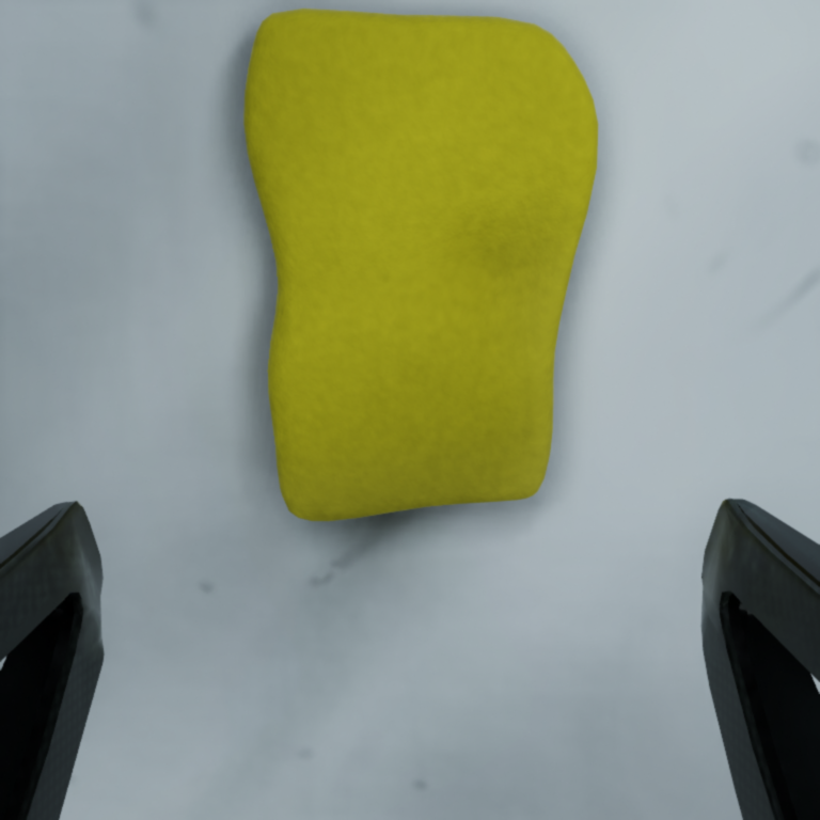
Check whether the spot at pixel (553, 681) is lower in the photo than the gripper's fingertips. yes
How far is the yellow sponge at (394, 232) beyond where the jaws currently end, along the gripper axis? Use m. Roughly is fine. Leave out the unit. 0.06
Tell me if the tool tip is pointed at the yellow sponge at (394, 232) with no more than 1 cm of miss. no
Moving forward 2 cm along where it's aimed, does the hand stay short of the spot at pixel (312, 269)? yes
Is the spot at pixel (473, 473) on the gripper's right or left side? right
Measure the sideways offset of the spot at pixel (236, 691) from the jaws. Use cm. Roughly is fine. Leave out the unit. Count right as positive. -4
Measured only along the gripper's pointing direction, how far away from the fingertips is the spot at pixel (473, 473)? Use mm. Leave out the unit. 43
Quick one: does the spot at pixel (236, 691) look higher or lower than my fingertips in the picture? lower
